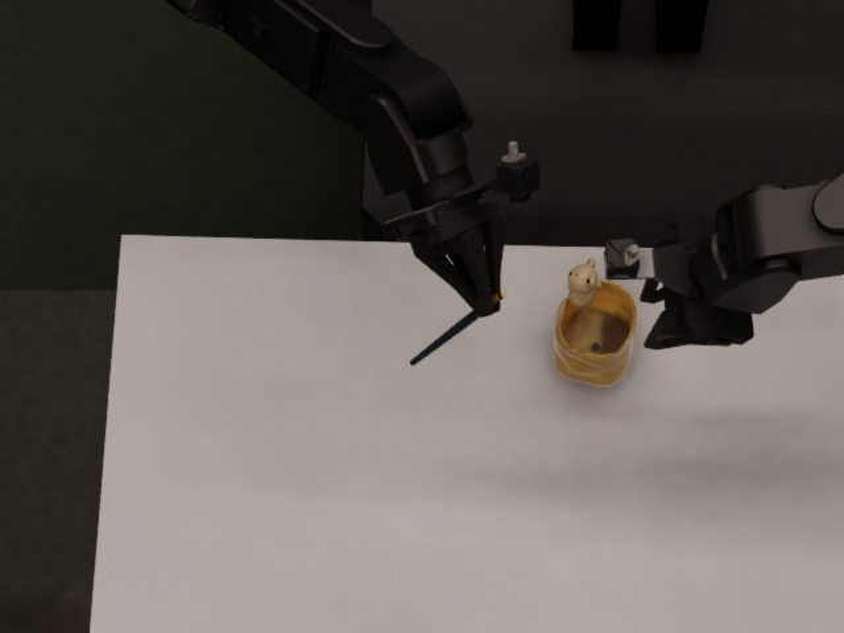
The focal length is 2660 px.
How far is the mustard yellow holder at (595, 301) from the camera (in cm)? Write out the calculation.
Actual size ≈ 9.6 cm
Edges: (586, 383), (601, 281)
Apparent size = √((601 - 586)² + (383 - 281)²) = 103 px
Depth = focal length · actual size / apparent size = 2660 · 9.6 / 103 = 247.9 cm
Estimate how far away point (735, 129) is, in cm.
296.3
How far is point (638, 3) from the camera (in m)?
3.028
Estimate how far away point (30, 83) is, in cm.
328.5
